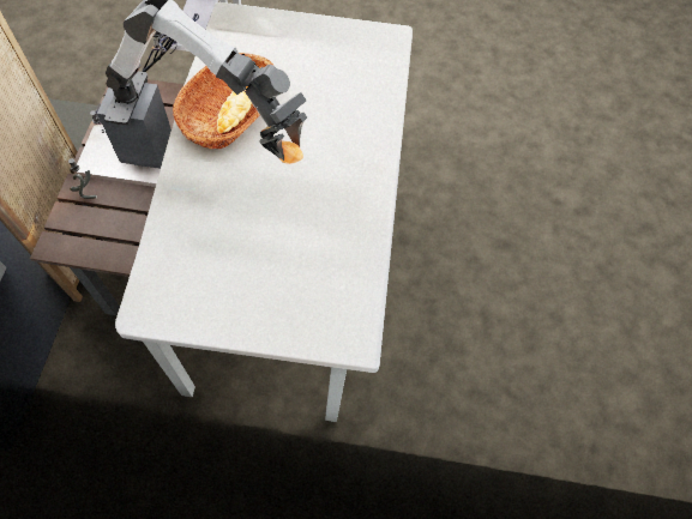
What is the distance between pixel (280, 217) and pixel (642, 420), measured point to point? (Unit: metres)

Approx. 1.5 m.

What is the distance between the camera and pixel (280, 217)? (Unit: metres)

Approx. 1.6 m.

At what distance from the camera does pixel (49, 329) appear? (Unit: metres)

Approx. 2.2 m.

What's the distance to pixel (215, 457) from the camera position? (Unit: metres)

Approx. 2.0 m.

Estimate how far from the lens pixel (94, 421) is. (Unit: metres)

Approx. 2.0 m.

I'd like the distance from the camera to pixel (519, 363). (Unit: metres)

Approx. 2.2 m.

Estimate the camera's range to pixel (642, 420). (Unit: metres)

Approx. 2.2 m.

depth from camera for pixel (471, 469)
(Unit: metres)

Approx. 2.1 m.

